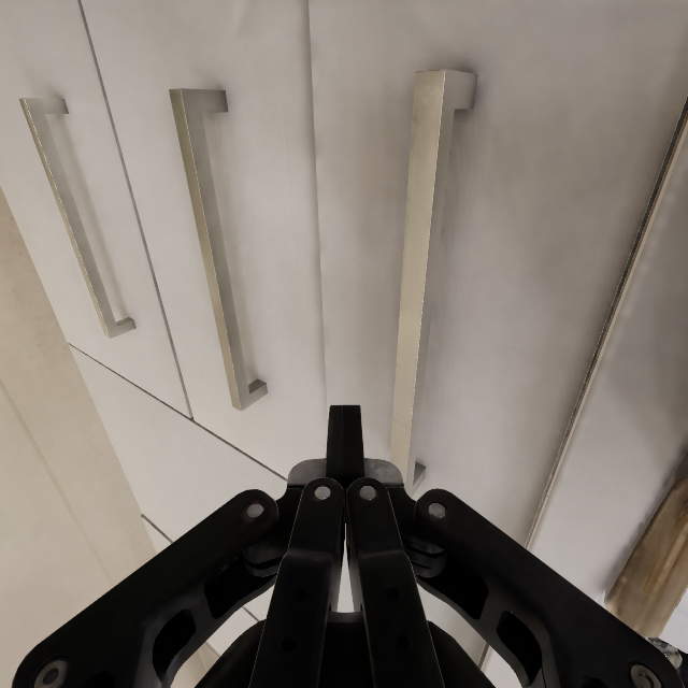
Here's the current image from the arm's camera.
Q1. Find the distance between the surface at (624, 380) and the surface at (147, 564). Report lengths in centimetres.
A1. 17.3 centimeters

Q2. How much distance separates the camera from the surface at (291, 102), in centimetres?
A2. 22.0 centimeters

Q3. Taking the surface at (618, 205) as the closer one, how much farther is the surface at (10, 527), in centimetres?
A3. 62.1 centimeters

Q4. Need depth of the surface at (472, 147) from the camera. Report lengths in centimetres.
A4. 17.0 centimeters

